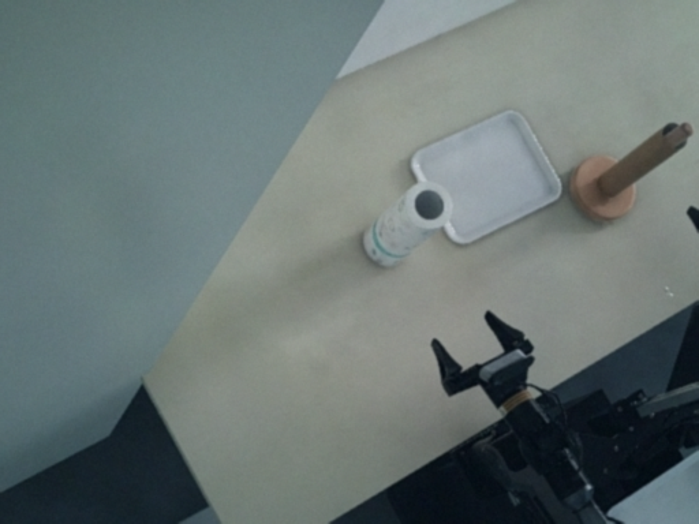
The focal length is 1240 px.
What distance separates the wooden paper towel holder seen at (589,198) from the camera? In m, please. Reply in plain English.
Close to 2.35 metres.

What distance separates the empty brown cardboard tube seen at (654,156) from the camera? In m, please. Reply in plain English.
Close to 2.18 metres.

What distance separates the spot at pixel (594,93) from the camera? In m, please. Reply in plain English.
Close to 2.44 metres.

What distance separates the white paper towel roll seen at (433,208) from the camera? In m, please. Reply in plain English.
Close to 2.05 metres.

What distance separates the white tray seen at (489,190) from the camera? In m, please. Reply in plain English.
Close to 2.32 metres.

